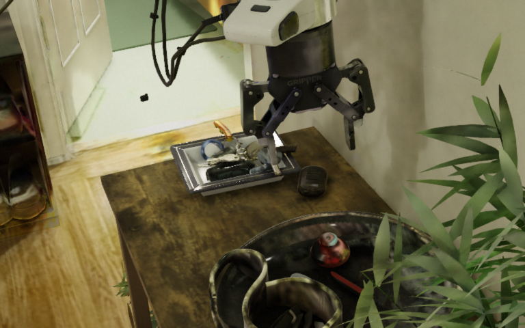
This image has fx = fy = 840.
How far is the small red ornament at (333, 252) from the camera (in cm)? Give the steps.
True size ≈ 4.6 cm
Edge pixels: (313, 243), (347, 259)
Size in the image = √((347 − 313)² + (259 − 243)²) = 38 px
Distance from the camera = focal length × true size / size in the image = 840 × 4.6 / 38 = 101.7 cm
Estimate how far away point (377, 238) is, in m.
0.42
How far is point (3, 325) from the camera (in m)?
2.13
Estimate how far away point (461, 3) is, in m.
0.86
